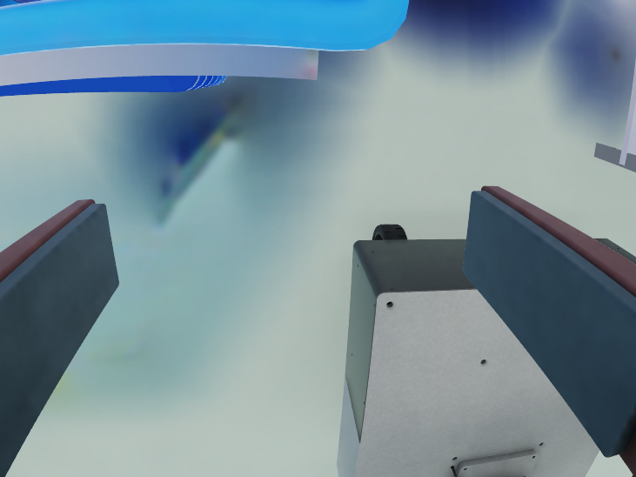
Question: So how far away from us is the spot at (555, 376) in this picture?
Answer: 6.2 cm

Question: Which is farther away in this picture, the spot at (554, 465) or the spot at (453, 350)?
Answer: the spot at (554, 465)

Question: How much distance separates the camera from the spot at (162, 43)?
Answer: 13.3 cm

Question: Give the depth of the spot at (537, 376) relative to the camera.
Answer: 68.3 cm

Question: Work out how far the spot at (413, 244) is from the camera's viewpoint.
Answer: 76.5 cm

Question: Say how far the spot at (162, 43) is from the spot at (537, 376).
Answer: 75.1 cm

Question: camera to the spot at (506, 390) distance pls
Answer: 68.6 cm

